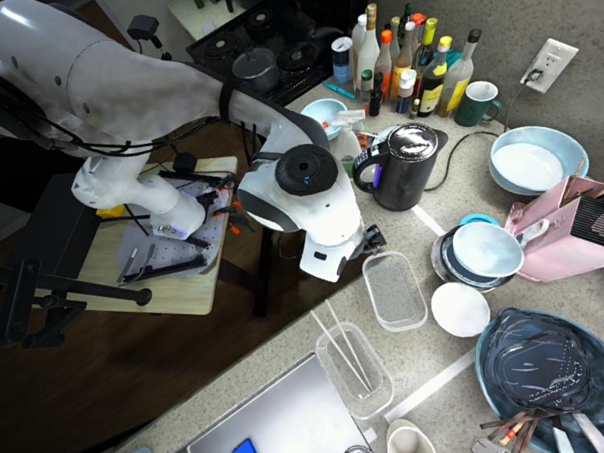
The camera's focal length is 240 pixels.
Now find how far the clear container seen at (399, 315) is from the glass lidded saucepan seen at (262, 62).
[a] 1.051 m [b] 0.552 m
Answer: a
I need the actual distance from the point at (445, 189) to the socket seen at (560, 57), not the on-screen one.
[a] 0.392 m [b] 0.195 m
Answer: a
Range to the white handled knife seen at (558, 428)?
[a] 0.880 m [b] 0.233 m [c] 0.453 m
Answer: c
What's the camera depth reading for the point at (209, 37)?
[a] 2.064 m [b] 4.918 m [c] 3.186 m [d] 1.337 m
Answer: d
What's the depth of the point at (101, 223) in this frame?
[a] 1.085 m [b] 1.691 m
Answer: a
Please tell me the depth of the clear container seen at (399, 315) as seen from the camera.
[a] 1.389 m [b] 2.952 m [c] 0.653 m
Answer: c
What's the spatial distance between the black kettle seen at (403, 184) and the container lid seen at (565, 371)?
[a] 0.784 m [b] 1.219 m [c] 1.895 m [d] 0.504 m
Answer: d
